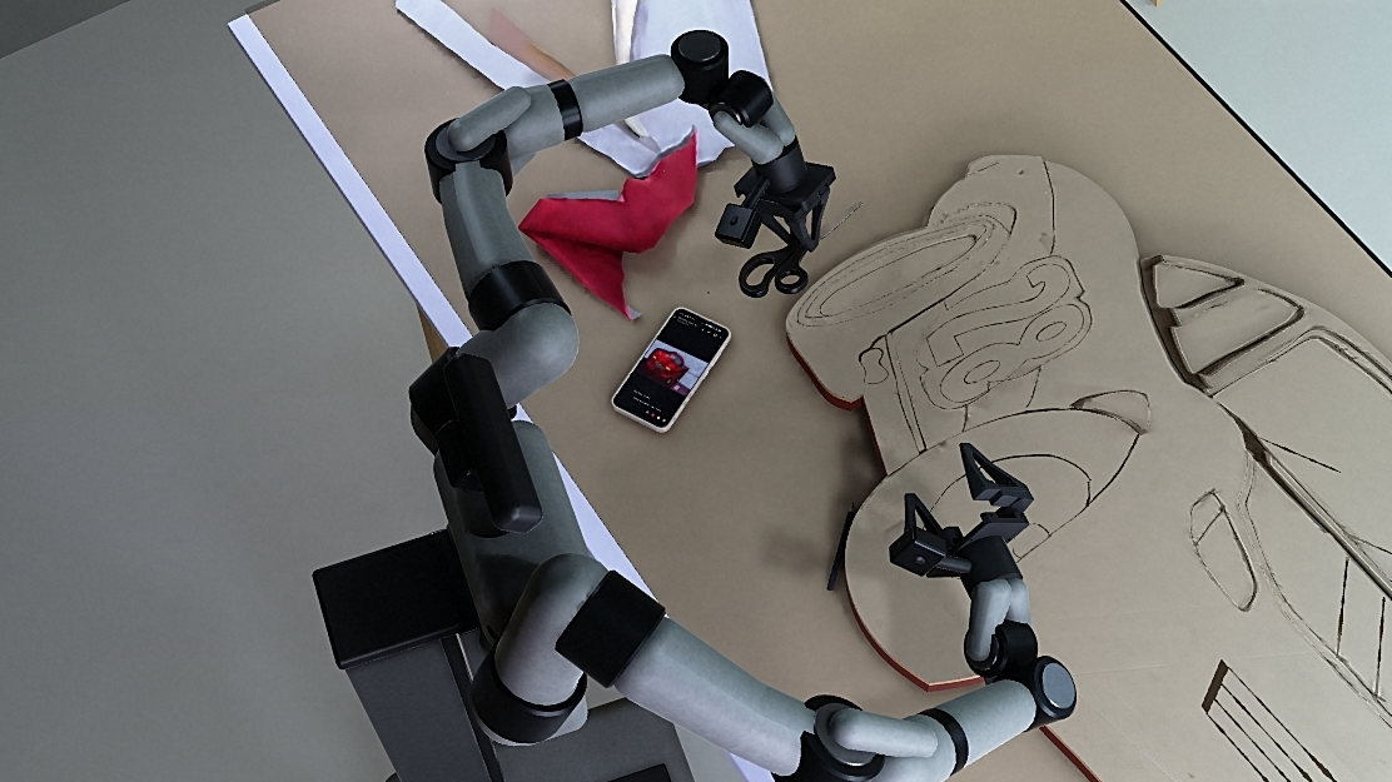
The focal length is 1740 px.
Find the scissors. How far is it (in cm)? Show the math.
Location: (791, 260)
Opposite edges: (740, 273), (800, 266)
Size in the image = √((800 − 740)² + (273 − 266)²) = 60 px
Real size ≈ 6.9 cm
Depth = focal length × real size / size in the image = 1740 × 6.9 / 60 = 200.1 cm
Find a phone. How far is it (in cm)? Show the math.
Location: (679, 335)
Opposite edges: (644, 350), (697, 386)
Size in the image = √((697 − 644)² + (386 − 350)²) = 64 px
Real size ≈ 8.1 cm
Depth = focal length × real size / size in the image = 1740 × 8.1 / 64 = 220.2 cm
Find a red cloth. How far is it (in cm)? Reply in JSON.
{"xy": [575, 232], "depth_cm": 217.3}
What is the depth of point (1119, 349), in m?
2.036
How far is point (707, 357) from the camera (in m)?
2.091
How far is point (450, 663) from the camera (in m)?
1.805
